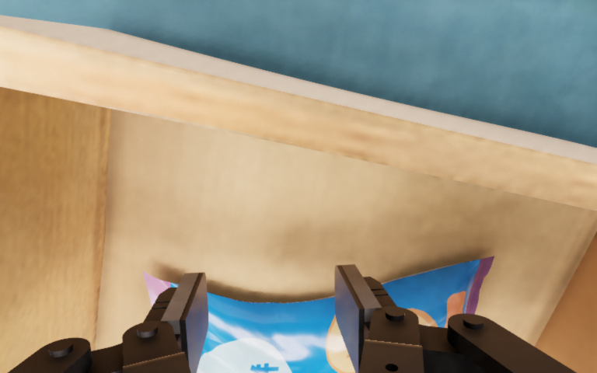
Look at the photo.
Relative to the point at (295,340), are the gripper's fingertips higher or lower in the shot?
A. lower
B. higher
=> B
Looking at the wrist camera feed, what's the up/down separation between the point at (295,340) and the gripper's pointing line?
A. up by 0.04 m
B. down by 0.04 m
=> B
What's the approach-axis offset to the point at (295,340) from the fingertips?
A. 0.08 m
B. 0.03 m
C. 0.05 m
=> C
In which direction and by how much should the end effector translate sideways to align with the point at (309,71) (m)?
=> Right by 0.02 m.
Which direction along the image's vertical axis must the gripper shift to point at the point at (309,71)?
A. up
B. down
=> A
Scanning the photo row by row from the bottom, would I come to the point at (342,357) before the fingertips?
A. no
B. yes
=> B
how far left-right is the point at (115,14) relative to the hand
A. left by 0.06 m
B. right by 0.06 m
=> A
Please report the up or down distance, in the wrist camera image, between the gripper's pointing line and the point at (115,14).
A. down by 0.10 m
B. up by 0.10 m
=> B
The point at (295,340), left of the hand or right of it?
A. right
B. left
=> A
